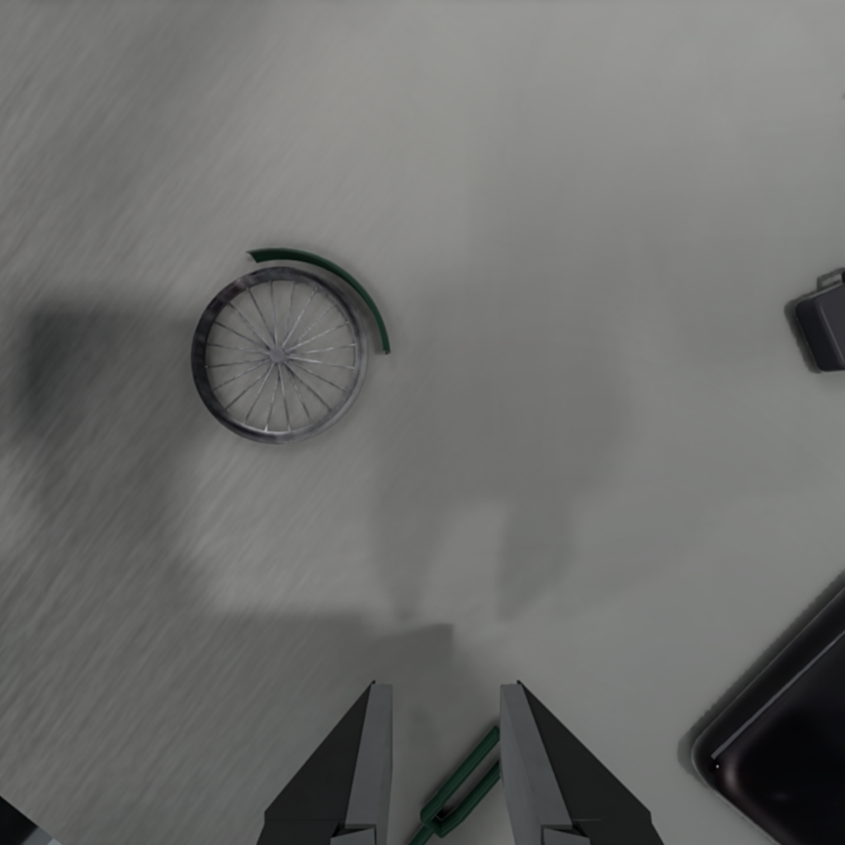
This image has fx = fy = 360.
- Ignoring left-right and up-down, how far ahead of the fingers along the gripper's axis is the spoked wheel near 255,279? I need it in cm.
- Approximately 3.4 centimetres.
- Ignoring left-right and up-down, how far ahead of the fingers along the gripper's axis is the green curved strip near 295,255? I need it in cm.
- Approximately 3.5 centimetres.
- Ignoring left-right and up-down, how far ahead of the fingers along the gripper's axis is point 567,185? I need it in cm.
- Approximately 3.9 centimetres.
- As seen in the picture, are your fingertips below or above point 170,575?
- Below.
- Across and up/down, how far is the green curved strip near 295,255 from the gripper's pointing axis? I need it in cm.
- 5.5 centimetres left, 15.2 centimetres up.
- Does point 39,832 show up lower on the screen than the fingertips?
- Yes.
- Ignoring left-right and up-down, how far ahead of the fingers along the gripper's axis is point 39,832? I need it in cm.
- Approximately 14.4 centimetres.
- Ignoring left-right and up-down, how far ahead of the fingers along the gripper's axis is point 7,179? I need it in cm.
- Approximately 3.8 centimetres.
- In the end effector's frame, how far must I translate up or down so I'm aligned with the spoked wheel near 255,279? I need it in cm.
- 14.2 centimetres up.
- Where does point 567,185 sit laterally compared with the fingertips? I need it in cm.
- 4.9 centimetres right.
